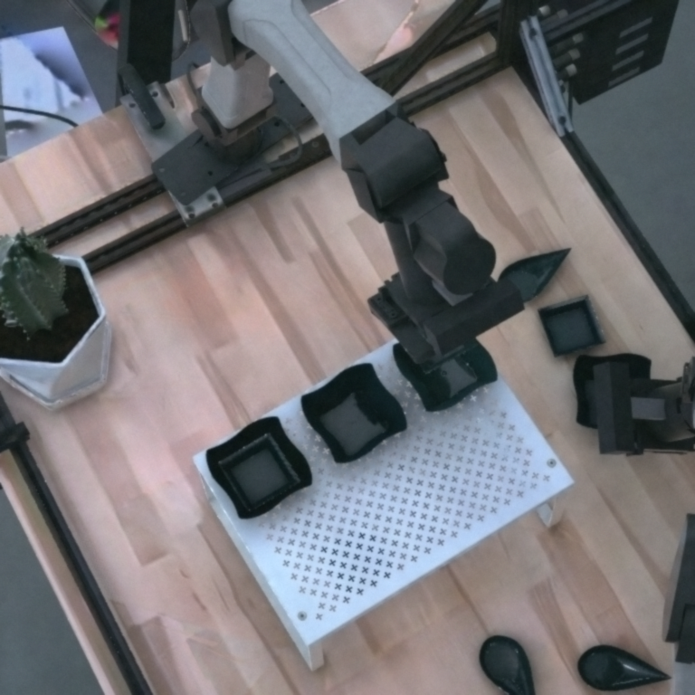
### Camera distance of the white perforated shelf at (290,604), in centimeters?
Approximately 181 centimeters

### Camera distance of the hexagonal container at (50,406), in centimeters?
Approximately 202 centimeters

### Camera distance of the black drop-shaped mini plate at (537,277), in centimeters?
Approximately 209 centimeters

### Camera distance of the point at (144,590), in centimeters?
Approximately 197 centimeters

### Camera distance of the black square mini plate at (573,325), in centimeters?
Approximately 207 centimeters

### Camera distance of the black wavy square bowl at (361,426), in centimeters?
Approximately 187 centimeters

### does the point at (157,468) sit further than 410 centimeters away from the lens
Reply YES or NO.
NO

